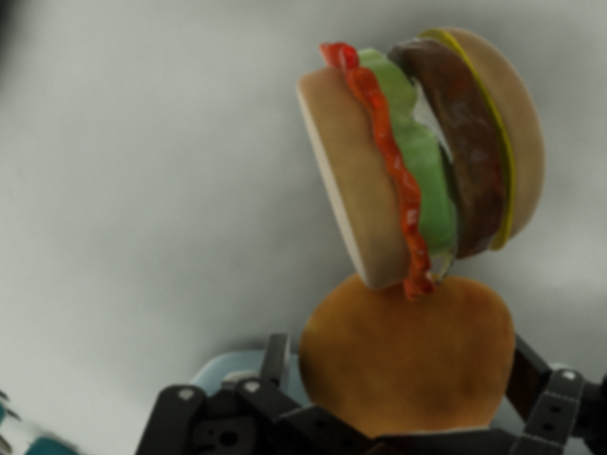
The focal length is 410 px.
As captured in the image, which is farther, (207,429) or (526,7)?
(526,7)

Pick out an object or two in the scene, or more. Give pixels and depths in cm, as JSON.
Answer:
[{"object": "toy burger", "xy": [463, 122], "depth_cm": 8.6}]

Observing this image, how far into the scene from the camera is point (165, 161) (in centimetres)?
18.3

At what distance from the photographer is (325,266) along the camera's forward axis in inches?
7.60

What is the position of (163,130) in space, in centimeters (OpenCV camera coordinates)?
(-6.3, -4.4, 17.5)

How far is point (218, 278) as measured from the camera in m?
0.210

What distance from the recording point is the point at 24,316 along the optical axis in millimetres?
279

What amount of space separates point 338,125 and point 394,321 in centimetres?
6.5

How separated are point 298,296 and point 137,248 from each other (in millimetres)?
92

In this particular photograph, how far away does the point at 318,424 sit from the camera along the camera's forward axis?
0.286 ft

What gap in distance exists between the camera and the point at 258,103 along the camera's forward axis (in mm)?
161

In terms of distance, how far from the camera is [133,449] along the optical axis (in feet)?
1.164

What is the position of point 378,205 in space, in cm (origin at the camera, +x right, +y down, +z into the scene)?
(1.6, -0.5, 8.9)

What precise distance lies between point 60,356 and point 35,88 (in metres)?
0.225

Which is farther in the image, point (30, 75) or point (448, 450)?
point (30, 75)

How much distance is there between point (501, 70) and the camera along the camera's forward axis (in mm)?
88

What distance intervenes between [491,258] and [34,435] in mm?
598

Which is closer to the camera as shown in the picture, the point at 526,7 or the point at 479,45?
the point at 479,45
